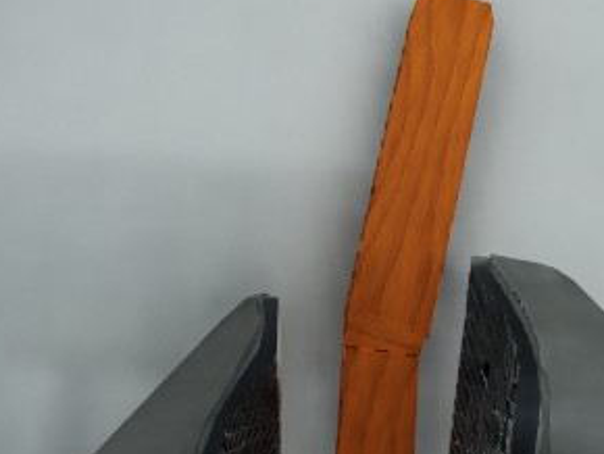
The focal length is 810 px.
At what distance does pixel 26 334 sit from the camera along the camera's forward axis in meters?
0.153

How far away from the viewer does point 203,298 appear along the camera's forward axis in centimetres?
15.3

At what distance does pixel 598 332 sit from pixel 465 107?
64mm

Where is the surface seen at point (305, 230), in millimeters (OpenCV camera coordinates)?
(1, 0, 153)

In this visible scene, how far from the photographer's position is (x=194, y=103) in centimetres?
15.5

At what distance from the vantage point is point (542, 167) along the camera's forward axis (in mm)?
153

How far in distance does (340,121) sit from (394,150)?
16mm

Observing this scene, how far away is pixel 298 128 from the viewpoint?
15.4cm

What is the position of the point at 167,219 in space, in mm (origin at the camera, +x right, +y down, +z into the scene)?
(-25, -2, 154)

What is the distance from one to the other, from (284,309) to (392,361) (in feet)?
0.078

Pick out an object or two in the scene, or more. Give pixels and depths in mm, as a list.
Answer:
- curved orange beam [417,257]: 141 mm

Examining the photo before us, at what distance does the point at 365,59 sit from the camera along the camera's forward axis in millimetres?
155

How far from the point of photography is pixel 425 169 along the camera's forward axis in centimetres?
14.2

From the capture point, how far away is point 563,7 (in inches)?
6.09
